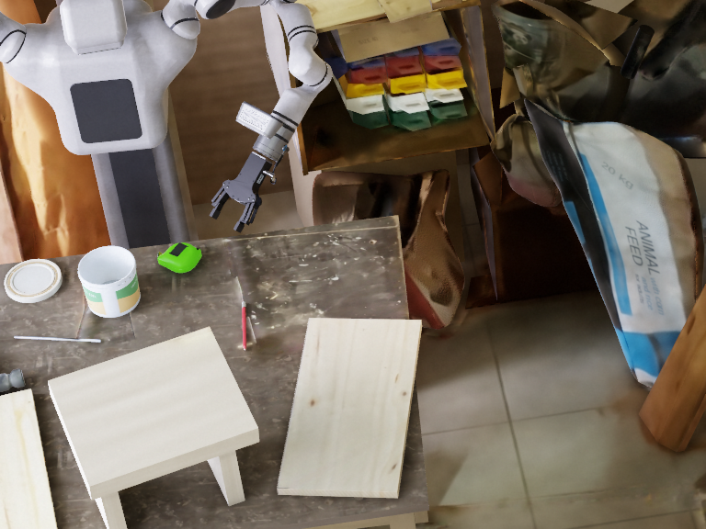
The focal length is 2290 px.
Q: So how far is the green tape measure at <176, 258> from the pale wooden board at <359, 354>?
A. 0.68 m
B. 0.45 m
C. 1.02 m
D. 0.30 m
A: B.
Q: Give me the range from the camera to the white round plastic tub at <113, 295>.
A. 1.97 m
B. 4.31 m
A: B.
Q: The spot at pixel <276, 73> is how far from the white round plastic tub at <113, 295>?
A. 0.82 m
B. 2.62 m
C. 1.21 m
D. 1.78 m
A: C.
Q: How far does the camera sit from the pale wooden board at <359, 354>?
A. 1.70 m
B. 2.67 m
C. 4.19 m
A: C.
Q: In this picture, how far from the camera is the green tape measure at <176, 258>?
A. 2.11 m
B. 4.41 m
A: B.
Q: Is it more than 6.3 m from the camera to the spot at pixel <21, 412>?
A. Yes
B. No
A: B.
